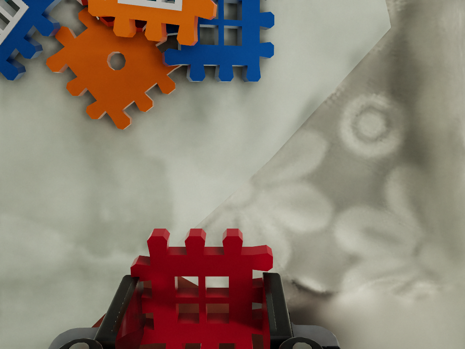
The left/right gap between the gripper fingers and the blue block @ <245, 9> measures 1.6 centimetres to the right.
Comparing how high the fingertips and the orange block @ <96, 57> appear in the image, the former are lower.
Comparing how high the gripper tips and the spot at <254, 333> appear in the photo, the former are higher.
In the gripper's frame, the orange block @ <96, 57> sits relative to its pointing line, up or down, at 8.2 centimetres up.
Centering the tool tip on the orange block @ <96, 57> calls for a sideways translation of 4.7 centimetres to the left.
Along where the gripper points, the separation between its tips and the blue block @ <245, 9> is 5.7 centimetres.
